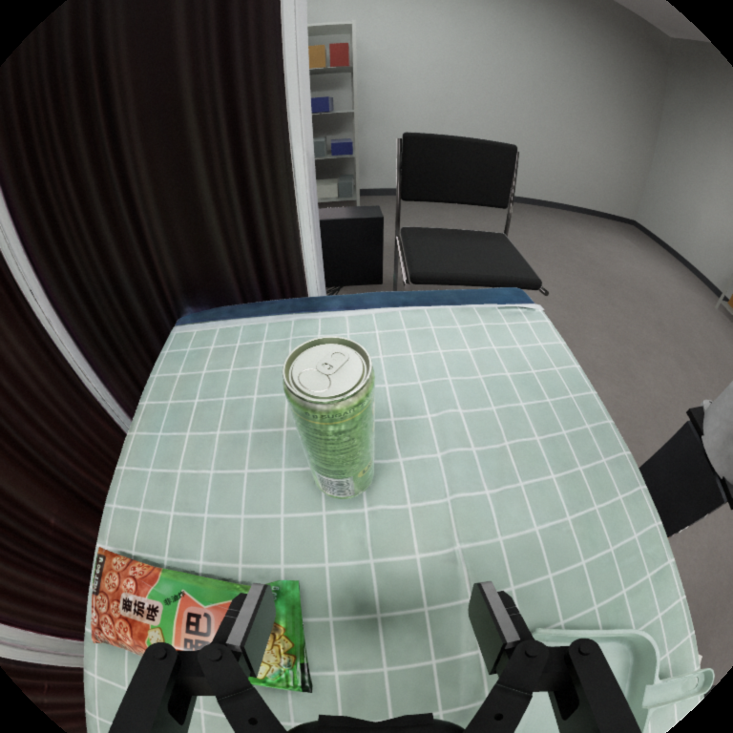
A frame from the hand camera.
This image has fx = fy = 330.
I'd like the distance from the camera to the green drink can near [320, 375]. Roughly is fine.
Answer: 19 centimeters
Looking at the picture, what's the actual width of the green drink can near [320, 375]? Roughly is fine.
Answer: 5 centimeters
